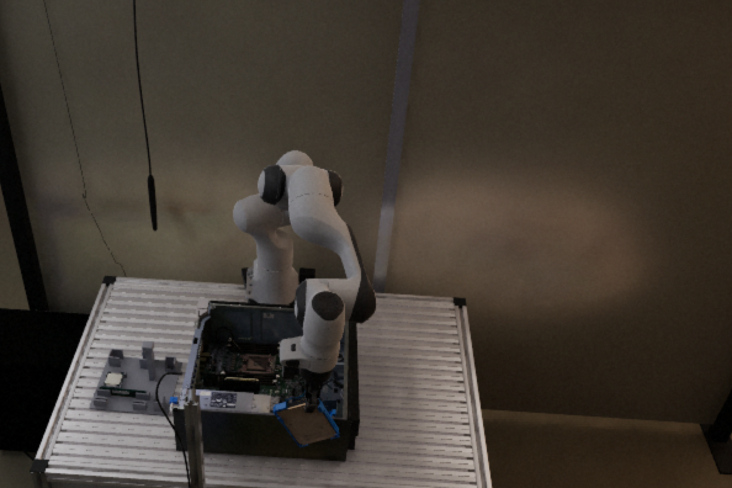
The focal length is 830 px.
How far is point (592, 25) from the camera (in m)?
2.349
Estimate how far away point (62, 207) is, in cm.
287.2
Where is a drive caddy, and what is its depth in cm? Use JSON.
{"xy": [295, 417], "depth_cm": 200.2}
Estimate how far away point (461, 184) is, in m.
2.707
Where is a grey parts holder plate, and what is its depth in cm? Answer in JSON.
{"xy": [150, 367], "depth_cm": 237.3}
